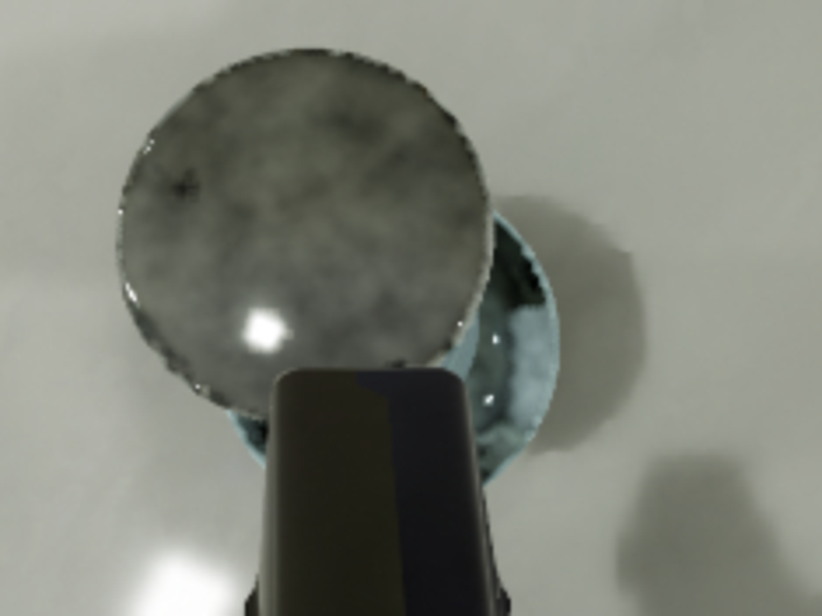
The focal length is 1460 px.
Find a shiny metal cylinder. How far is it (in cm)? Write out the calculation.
Pixel: (306, 180)
Edges: (118, 269), (489, 189)
Span in the image = √((489 − 118)² + (269 − 189)²) = 380 px
True span ≈ 3.8 cm
Distance = focal length × true span ÷ span in the image = 1460 × 3.8 ÷ 380 = 14.6 cm
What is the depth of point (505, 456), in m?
0.213
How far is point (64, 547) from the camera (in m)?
0.223
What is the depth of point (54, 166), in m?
0.233
